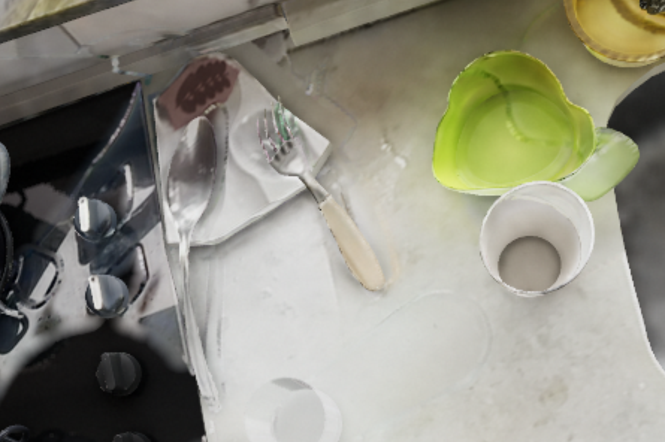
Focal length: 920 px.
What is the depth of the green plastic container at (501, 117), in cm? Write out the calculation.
Real span ≈ 13.5 cm
Edge pixels: (439, 119), (612, 129)
Span in pixels = √((612 − 439)² + (129 − 119)²) = 173 px
Distance from the camera = focal length × real span / span in pixels = 920 × 13.5 / 173 = 71.8 cm
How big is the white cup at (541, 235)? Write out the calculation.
Real span ≈ 8.2 cm
Edge pixels: (484, 264), (588, 212)
Span in pixels = √((588 − 484)² + (264 − 212)²) = 116 px
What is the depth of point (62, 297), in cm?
85.9
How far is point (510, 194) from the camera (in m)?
0.677
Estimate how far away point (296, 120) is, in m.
0.814
